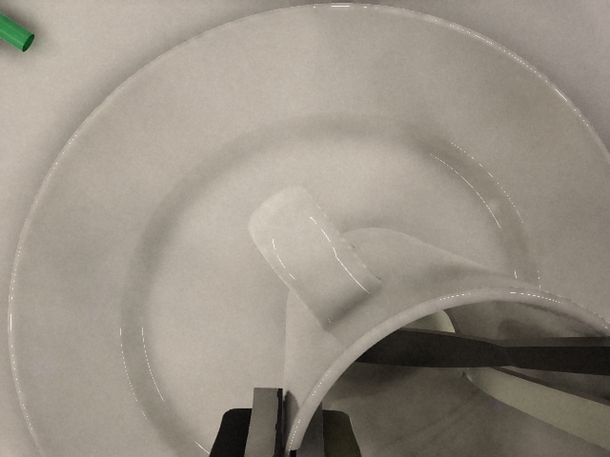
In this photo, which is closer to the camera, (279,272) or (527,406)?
(279,272)

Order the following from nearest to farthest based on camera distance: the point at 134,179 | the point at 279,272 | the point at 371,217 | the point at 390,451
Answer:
the point at 279,272 < the point at 390,451 < the point at 134,179 < the point at 371,217

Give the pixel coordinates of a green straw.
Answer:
[14, 34]

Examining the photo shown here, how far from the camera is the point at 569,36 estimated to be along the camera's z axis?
26.9 centimetres

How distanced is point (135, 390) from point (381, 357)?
11.6cm

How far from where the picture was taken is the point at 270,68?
235 millimetres

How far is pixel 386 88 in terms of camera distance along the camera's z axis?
0.800ft

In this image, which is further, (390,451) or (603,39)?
(603,39)

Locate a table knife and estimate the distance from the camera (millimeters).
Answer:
[397, 351], 194 millimeters

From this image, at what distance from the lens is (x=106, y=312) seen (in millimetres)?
253

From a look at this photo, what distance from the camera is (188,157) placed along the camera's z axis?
0.244 m

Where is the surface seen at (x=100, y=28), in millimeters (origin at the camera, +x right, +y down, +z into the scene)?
(-79, -78, 249)

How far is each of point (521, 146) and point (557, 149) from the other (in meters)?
0.013

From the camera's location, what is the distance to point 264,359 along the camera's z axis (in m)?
0.272

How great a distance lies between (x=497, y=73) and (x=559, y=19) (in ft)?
0.172

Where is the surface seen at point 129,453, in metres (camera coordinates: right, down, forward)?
(-0.073, 0.093, 0.265)

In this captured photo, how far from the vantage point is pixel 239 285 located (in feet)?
0.867

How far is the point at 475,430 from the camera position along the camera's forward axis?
20.4 cm

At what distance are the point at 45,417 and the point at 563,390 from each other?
192mm
